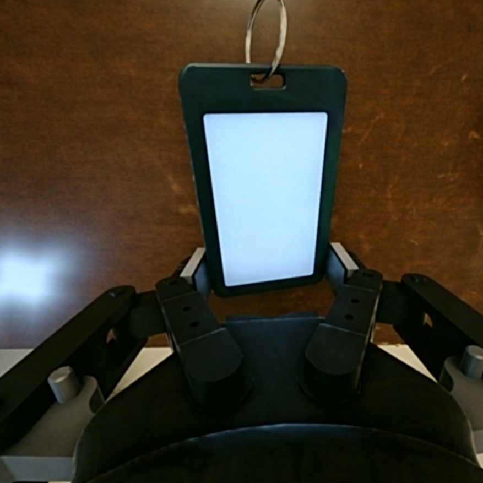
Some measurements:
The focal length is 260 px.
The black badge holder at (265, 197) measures 7 centimetres across.
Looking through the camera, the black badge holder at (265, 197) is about 13 centimetres away.
